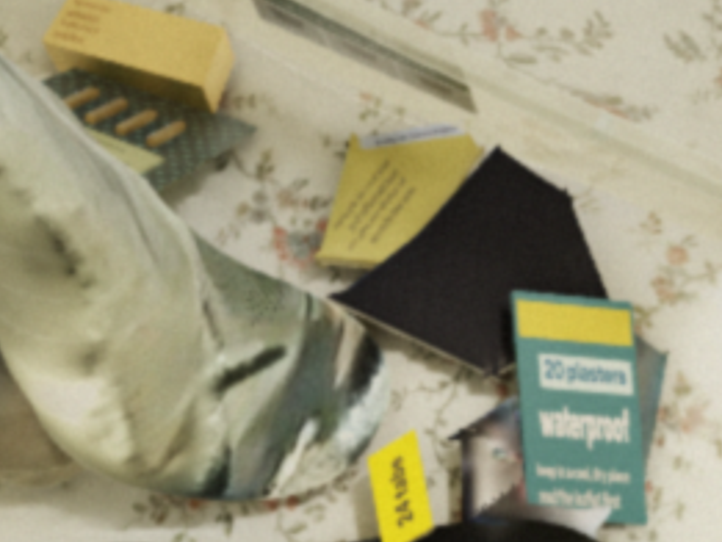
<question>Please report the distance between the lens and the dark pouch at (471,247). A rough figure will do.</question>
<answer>The distance between the lens and the dark pouch at (471,247) is 111 cm.</answer>
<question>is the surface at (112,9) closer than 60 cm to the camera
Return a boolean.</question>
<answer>false</answer>
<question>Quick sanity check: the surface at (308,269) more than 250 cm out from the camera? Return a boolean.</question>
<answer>false</answer>
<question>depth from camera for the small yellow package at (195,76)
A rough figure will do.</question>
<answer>The scene depth at the small yellow package at (195,76) is 115 cm.</answer>
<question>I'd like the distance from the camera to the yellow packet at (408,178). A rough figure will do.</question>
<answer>The yellow packet at (408,178) appears at a camera distance of 113 cm.</answer>
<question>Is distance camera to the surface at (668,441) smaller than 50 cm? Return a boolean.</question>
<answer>false</answer>
